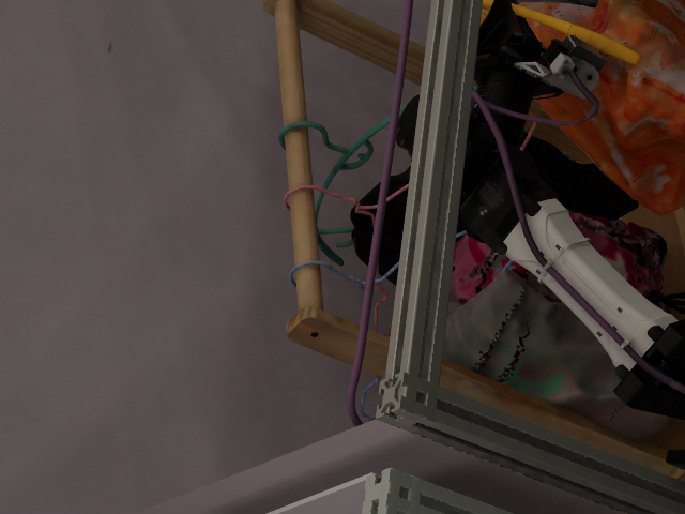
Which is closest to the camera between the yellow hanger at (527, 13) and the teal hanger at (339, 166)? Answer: the yellow hanger
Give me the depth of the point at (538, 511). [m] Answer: 1.95 metres
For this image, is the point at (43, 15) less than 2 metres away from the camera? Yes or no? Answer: no
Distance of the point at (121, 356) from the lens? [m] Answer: 2.97 metres
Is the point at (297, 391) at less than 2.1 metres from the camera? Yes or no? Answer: no
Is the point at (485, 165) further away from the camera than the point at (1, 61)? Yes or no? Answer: no
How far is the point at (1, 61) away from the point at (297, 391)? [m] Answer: 0.55 metres
